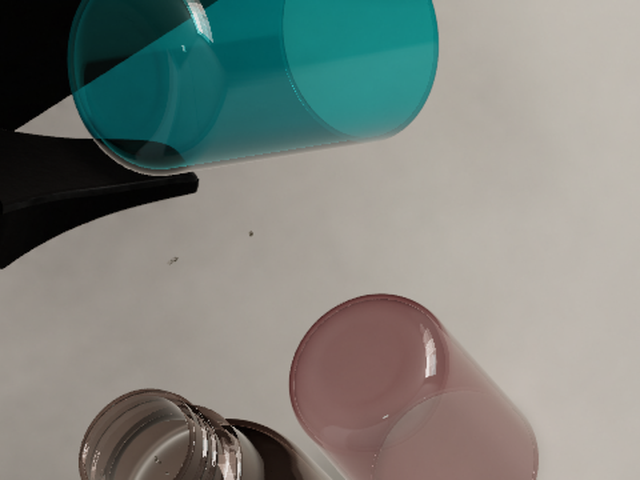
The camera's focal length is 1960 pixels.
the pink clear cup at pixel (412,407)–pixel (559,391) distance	4.5 inches.
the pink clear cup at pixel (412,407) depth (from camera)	26.8 inches.
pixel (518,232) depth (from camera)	32.2 inches.
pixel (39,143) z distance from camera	23.3 inches.
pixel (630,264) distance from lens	31.1 inches.
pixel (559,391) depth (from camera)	30.5 inches.
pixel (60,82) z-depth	52.0 inches.
